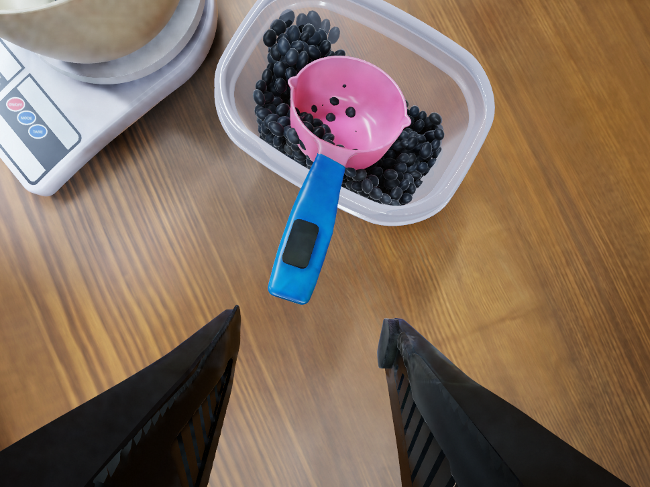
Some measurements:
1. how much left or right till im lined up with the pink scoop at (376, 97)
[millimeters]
40 mm right
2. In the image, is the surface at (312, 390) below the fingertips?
yes
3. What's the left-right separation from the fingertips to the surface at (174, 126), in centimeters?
12.1 cm left
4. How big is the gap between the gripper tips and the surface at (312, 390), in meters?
0.164 m
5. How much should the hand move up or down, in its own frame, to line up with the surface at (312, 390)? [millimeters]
143 mm down
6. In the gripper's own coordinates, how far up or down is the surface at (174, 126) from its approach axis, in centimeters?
3.1 cm up
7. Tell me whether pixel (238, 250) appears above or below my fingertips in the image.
above
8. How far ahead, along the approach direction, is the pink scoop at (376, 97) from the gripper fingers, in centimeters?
17.1 cm
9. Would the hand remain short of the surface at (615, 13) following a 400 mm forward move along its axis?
no
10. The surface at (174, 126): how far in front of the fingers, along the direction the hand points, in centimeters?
19.7 cm
